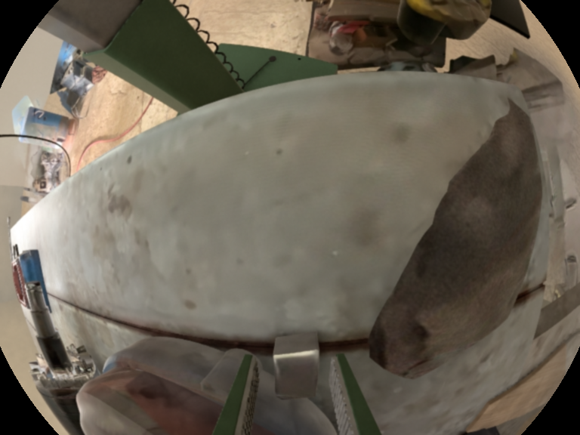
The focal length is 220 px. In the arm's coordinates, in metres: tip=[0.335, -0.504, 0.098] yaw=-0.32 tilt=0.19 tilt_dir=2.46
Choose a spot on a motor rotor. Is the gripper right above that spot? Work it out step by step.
Motor rotor: pixel (86, 356)
Going straight down, the gripper lands at: (295, 366)
Error right in the picture ≈ -0.316 m
Error up in the picture ≈ -0.120 m (as if seen from straight overhead; perspective puts the point's pixel above the landing spot)
Picture right, in the arm's axes = (cos(yaw), sin(yaw)) = (cos(-0.32), sin(-0.32)) = (0.949, -0.315)
Picture up, in the arm's axes = (-sin(yaw), cos(yaw)) = (0.315, 0.949)
Move = error right × picture right + error up × picture up = -0.316 × (0.949, -0.315) + (-0.120) × (0.315, 0.949) = (-0.338, -0.014) m
New position = tip + move = (0.335, -0.504) + (-0.338, -0.014) = (-0.003, -0.518) m
Distance to move = √((-0.338)² + (-0.014)²) = 0.338 m
Lined up (within 0.02 m)? 0.338 ≥ 0.02, so no
